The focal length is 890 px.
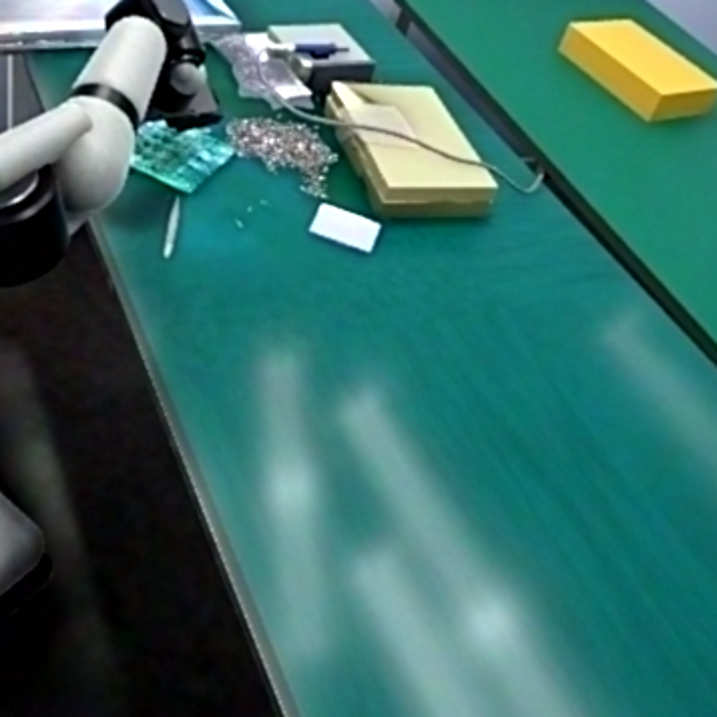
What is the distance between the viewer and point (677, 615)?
3.271ft

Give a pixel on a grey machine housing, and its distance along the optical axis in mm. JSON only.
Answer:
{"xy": [310, 55], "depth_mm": 1508}

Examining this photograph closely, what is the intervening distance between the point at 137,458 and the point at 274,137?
0.780 m

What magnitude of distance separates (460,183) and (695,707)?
754mm

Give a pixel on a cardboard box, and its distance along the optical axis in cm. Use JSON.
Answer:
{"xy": [356, 159], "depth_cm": 139.3}

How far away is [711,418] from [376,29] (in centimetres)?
104.1

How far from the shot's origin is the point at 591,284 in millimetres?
1360

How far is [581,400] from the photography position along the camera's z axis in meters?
1.181

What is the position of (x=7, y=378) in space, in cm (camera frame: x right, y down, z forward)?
(-74.5, 3.6, 189.2)

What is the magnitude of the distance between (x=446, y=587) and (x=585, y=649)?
5.81 inches

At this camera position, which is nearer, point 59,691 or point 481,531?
point 481,531

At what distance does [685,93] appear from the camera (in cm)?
178.2

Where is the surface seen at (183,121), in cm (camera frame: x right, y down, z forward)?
(-19.7, -26.9, 97.4)

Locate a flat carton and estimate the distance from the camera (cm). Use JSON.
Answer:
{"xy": [444, 179], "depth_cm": 134.5}

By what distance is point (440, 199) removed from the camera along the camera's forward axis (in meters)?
1.349

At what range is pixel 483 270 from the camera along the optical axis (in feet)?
4.320

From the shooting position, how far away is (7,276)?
0.613 m

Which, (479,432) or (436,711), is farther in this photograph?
(479,432)

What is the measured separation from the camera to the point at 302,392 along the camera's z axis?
1.070 m

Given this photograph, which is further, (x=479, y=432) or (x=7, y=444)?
(x=7, y=444)
